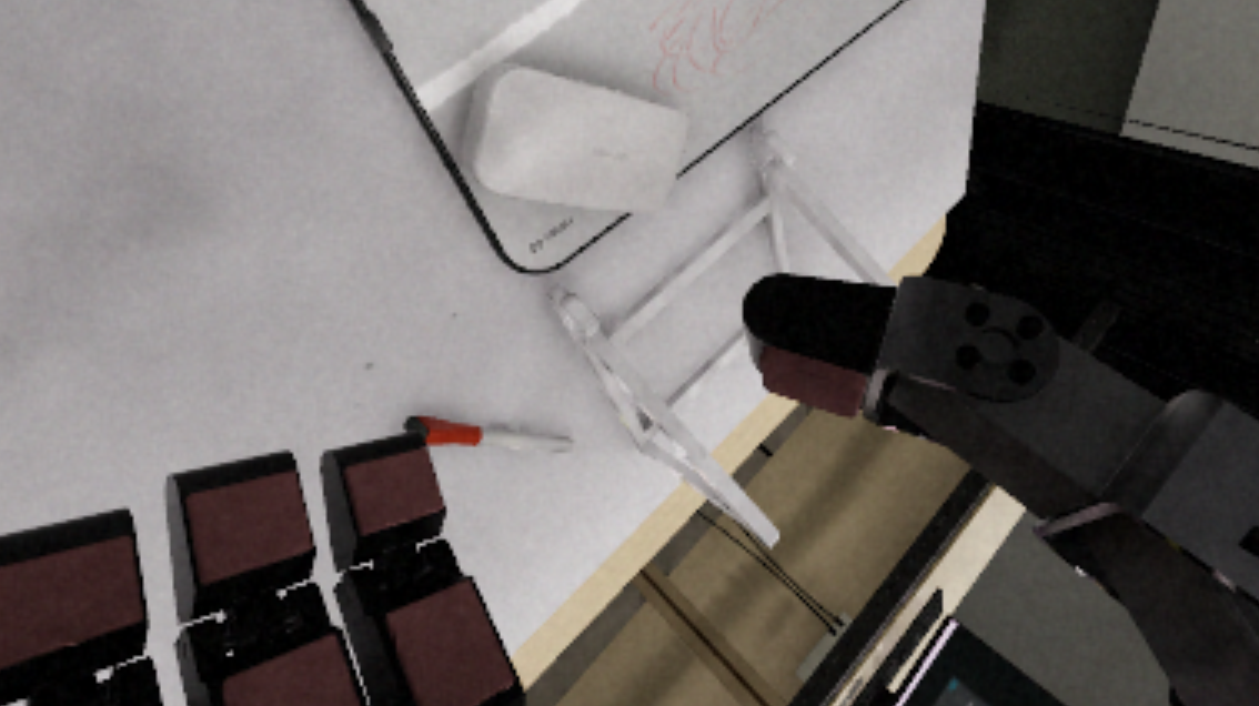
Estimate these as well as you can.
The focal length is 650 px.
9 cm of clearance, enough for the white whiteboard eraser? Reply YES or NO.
YES.
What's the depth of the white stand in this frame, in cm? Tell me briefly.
The camera is 42.6 cm from the white stand.
